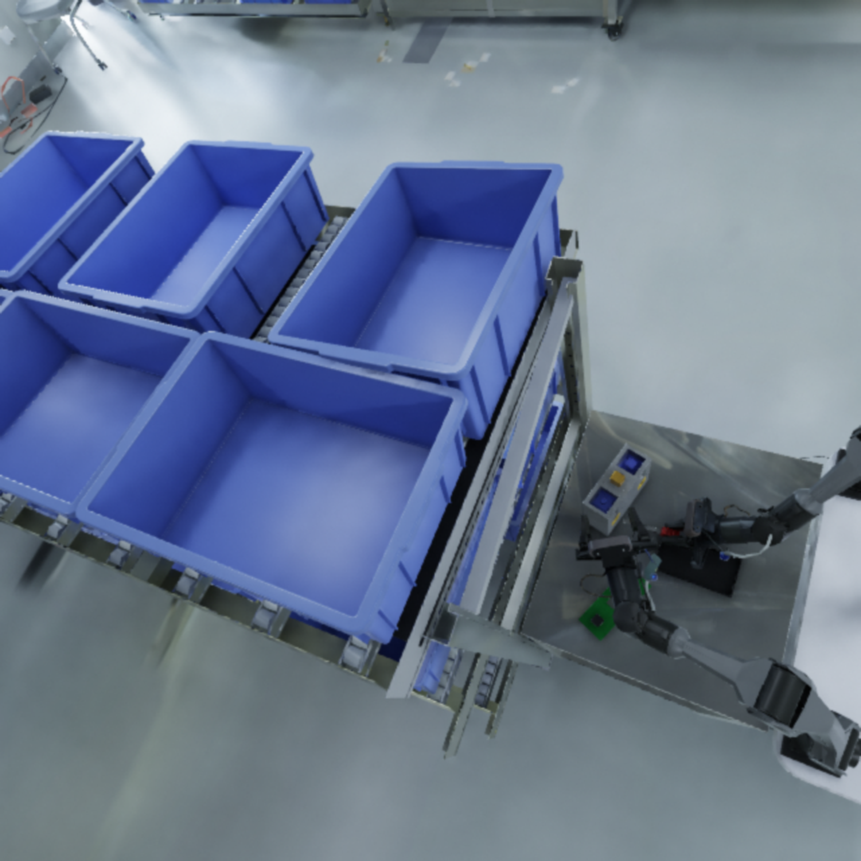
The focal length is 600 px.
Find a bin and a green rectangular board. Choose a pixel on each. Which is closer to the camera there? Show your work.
Bin: pixel (459, 306), depth ~ 116.2 cm
Green rectangular board: pixel (599, 618), depth ~ 134.5 cm
Comparison: 116.2 < 134.5
Answer: bin
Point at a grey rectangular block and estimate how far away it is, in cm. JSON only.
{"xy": [619, 486], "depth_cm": 131.5}
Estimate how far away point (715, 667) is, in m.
1.00
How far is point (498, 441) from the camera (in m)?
1.02
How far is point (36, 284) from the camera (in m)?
1.31
